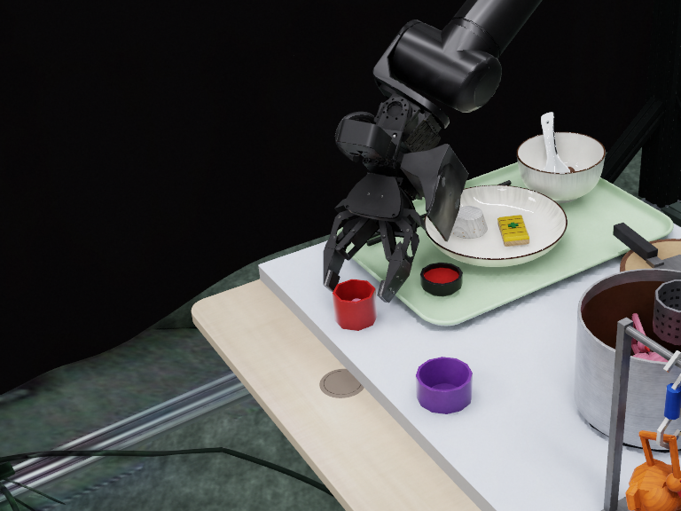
- distance camera to the purple container at (438, 376): 1186 millimeters
- measured depth of point (399, 445): 1147 millimeters
- measured distance the cleaver at (631, 237) to the red cup at (350, 309): 350 millimeters
- measured depth of the white ceramic spoon at (550, 145): 1508 millimeters
- the rail stand at (610, 497) z-depth: 996 millimeters
- the red cup at (350, 309) depth estimate: 1271 millimeters
- point (527, 416) distance to camera: 1139 millimeters
